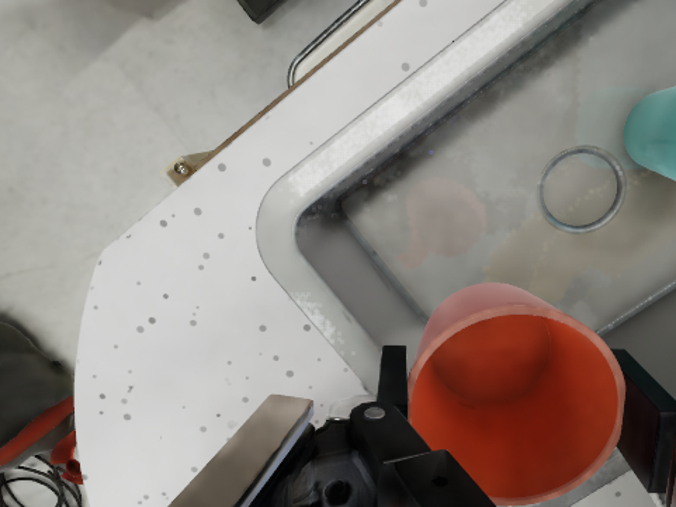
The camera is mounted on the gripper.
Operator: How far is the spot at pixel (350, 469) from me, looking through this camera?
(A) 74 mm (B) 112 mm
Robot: B
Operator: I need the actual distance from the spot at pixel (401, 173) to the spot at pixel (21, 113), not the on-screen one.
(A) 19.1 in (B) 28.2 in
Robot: B
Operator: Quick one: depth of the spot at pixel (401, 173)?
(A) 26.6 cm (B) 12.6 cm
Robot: A
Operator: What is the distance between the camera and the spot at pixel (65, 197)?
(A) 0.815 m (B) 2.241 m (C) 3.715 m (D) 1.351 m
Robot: A
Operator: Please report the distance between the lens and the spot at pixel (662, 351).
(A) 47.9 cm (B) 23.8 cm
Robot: B
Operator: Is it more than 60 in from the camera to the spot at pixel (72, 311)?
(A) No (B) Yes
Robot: A
